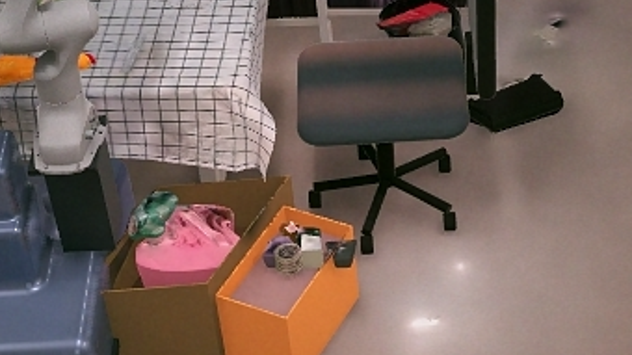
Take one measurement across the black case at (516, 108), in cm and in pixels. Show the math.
Physical size ≈ 13.2 cm
Endpoints: (509, 85), (521, 124)
Size in pixels = √((521 − 509)² + (124 − 85)²) = 41 px
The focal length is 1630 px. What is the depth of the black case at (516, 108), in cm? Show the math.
Depth = focal length × physical size ÷ size in pixels = 1630 × 13.2 ÷ 41 = 524.8 cm
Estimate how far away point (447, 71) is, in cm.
454.8
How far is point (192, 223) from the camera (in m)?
4.395
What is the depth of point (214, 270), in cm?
427.4
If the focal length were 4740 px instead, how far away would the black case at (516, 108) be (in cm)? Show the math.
Depth = focal length × physical size ÷ size in pixels = 4740 × 13.2 ÷ 41 = 1526.0 cm
